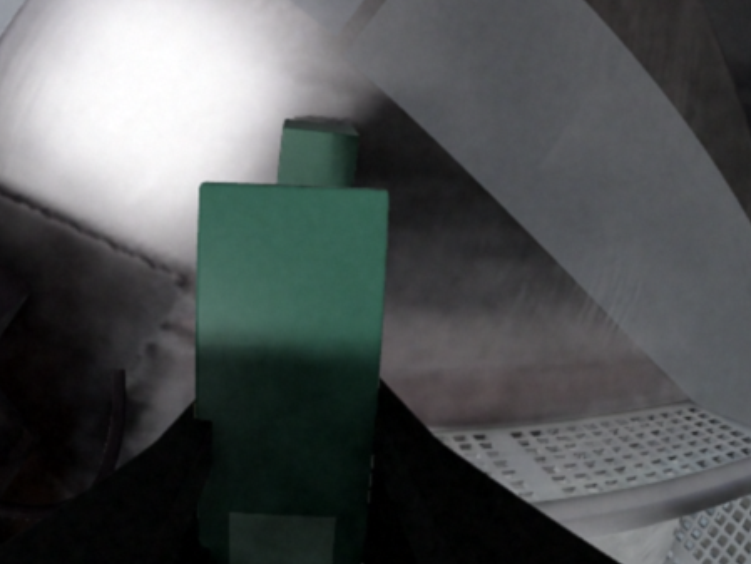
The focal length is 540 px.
[request] How much lateral travel brings the tool tip in line with the pale grey strip seen at (711, 332) in centimetres? Return JSON. Positive means right.
[reply] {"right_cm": 25.8}
[request] What is the remaining forward travel for the fingers to reach the pale grey strip seen at (711, 332) in centimetres? Return JSON.
[reply] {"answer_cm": 12.4}
